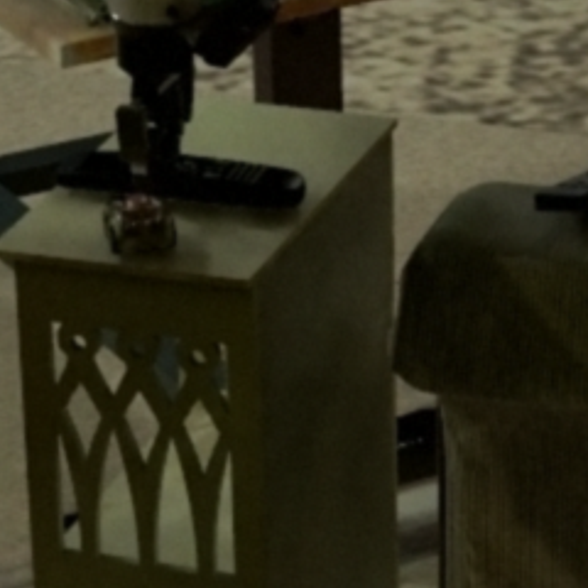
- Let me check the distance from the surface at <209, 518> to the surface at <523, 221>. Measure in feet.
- ~1.5 ft
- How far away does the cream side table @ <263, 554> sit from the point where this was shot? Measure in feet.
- It's about 11.6 ft away.
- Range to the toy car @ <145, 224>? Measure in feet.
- It's about 11.4 ft away.
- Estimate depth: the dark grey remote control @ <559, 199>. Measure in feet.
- Roughly 11.9 ft.
